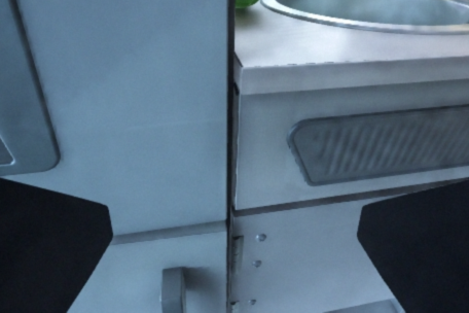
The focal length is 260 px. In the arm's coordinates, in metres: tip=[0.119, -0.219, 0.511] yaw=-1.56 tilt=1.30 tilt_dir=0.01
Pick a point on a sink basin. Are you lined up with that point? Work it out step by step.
Sink basin: at (289, 2)
Spot straight below the gripper: below the picture
Error right in the picture ≈ 0.052 m
Error up in the picture ≈ 0.222 m
Picture right, in the arm's axes = (cos(yaw), sin(yaw)) = (cos(-1.56), sin(-1.56)) = (0.011, -1.000)
Picture up, in the arm's axes = (-sin(yaw), cos(yaw)) = (1.000, 0.011)
Move = error right * picture right + error up * picture up = 0.052 * (0.011, -1.000) + 0.222 * (1.000, 0.011) = (0.223, -0.050) m
New position = tip + move = (0.119, -0.219) + (0.223, -0.050) = (0.342, -0.269) m
Distance to move = sqrt(0.223^2 + (-0.050)^2) = 0.229 m
Lined up (within 0.02 m)? 0.229 >= 0.02, so no
